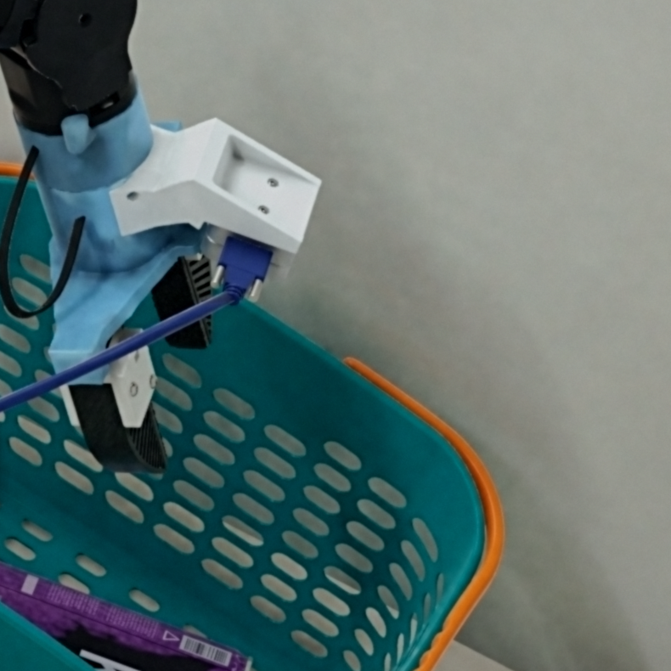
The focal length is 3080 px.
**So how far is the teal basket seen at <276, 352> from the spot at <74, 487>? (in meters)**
0.18

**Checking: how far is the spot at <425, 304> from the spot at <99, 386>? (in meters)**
0.27

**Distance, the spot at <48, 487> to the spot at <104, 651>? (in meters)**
0.14

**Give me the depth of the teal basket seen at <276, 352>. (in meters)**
1.63

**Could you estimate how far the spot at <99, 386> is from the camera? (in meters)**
1.41

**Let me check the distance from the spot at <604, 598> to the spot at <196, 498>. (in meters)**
0.25

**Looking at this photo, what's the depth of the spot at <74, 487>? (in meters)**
1.75

